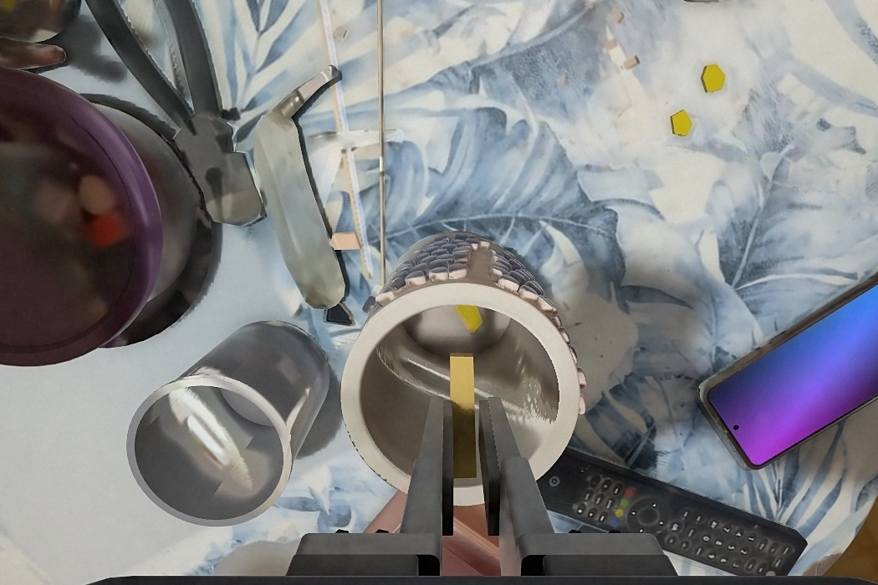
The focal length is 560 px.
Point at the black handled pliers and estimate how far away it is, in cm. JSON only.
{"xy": [211, 145], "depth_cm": 33.1}
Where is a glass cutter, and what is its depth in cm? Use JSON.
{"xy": [298, 252], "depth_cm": 33.0}
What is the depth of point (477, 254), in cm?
27.4
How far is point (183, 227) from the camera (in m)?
0.326
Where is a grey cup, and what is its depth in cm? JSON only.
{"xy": [247, 450], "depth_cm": 34.9}
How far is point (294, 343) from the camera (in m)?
0.345
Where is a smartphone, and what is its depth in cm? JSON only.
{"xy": [832, 347], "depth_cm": 36.5}
